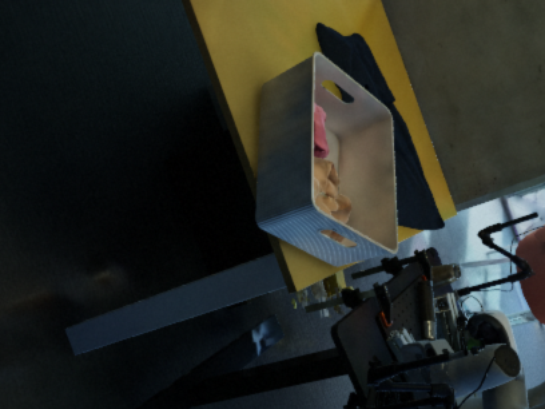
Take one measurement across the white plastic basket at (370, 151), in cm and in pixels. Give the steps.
True size ≈ 44.1 cm
Edge pixels: (326, 57), (326, 261)
Apparent size = 261 − 57 = 204 px
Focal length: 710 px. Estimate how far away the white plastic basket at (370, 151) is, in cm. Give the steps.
Depth = focal length × true size / apparent size = 710 × 44.1 / 204 = 153.5 cm
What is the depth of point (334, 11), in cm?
195.5
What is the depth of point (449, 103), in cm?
219.1
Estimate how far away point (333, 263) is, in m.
1.587
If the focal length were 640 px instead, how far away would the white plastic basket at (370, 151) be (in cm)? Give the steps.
Depth = focal length × true size / apparent size = 640 × 44.1 / 204 = 138.4 cm
